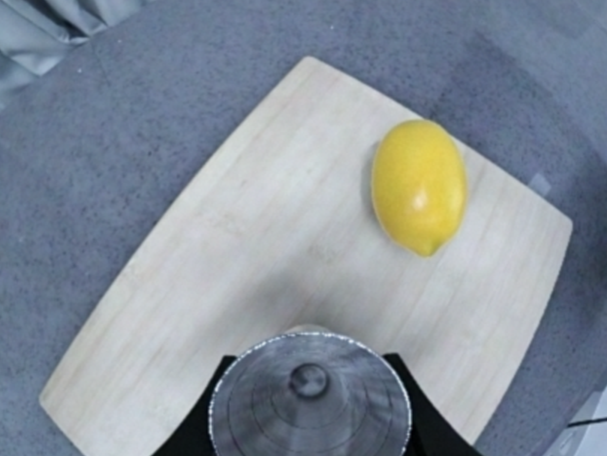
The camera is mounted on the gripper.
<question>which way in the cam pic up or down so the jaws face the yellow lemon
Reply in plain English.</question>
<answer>For the jaws to point directly at the yellow lemon, the camera frame direction is up.</answer>
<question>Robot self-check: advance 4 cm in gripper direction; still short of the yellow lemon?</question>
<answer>yes</answer>
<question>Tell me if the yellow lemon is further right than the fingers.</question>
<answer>yes</answer>
